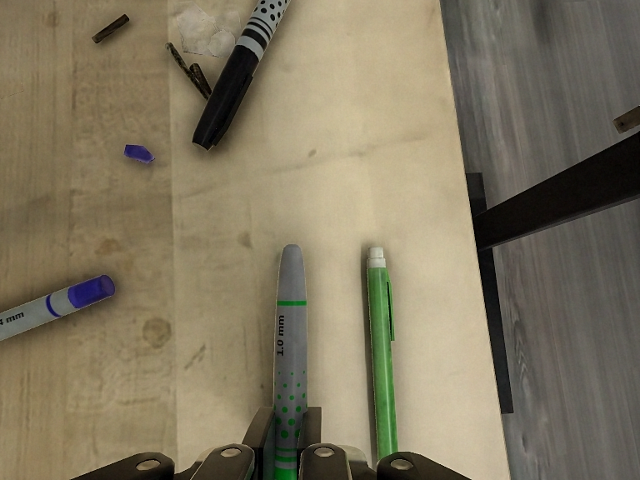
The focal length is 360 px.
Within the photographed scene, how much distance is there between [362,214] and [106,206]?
118mm

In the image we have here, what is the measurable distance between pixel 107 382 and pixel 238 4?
0.617 feet

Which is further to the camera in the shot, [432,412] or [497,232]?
[497,232]

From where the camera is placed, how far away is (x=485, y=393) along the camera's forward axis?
0.498 feet

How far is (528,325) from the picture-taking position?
107.0 cm

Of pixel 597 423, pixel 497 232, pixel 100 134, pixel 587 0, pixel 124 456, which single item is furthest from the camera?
pixel 587 0

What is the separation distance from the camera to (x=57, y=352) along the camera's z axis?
0.153 metres

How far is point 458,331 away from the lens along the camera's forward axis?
0.511ft

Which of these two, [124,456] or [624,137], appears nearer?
[124,456]

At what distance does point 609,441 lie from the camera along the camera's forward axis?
102.2 cm

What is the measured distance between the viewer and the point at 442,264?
0.160 m

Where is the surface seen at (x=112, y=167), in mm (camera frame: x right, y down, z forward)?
(-97, -34, 166)

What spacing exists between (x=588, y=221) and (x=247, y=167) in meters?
1.298

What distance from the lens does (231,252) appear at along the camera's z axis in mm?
160

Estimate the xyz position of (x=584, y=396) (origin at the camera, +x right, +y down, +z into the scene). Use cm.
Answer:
(77.3, 45.7, 104.0)

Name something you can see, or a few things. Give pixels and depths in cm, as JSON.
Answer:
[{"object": "green pencil", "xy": [389, 445], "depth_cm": 14.0}, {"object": "marker", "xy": [296, 301], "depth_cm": 12.9}]

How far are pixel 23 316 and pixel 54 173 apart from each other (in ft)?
0.214

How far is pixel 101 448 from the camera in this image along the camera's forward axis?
147 mm
